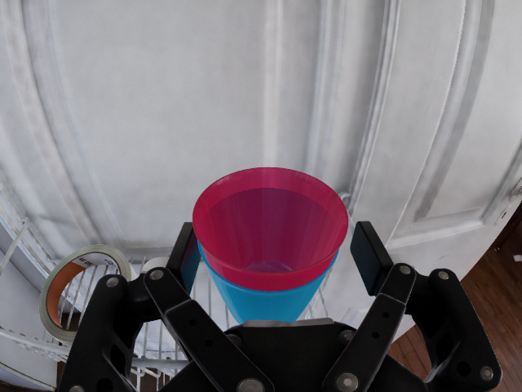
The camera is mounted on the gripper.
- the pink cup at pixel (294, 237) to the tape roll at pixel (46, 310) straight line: 22 centimetres.
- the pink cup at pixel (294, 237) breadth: 8 centimetres.
